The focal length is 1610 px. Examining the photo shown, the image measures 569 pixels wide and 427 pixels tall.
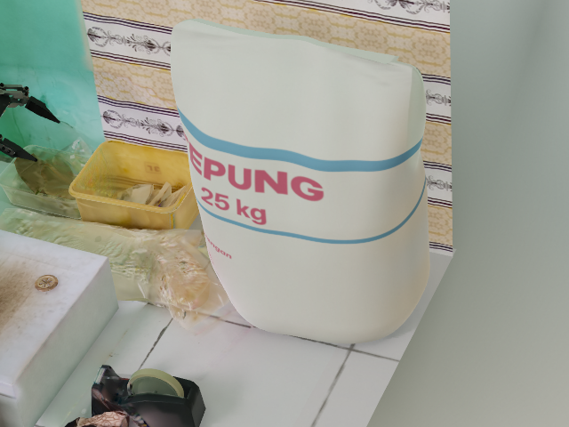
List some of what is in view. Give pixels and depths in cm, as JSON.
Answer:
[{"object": "white printed sack", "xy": [301, 243], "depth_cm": 241.4}, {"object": "clear plastic container", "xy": [15, 197], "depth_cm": 286.0}, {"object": "white rectangular block", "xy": [10, 343], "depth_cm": 245.3}]

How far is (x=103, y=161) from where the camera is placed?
2842mm

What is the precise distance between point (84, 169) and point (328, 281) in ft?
1.845

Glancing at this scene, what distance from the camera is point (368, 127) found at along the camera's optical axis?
2301mm

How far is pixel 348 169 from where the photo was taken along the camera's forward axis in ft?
7.621

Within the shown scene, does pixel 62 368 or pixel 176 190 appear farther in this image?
pixel 176 190

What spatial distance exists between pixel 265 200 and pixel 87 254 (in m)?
0.361

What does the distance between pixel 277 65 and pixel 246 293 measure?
39.1 cm

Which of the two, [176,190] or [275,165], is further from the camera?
[176,190]

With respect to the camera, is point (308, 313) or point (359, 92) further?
point (308, 313)

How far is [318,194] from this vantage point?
7.725 feet

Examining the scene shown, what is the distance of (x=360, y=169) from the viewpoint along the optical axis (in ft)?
7.613

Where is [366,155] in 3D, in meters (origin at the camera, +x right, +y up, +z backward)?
(0.118, 0.084, -2.312)

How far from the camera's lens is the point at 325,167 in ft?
7.629

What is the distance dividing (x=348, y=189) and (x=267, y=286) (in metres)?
0.249

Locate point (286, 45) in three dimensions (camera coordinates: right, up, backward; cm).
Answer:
(0.3, 24.3, -233.4)

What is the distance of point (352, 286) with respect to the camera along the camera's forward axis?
2.447 metres

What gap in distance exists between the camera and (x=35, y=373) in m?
2.440
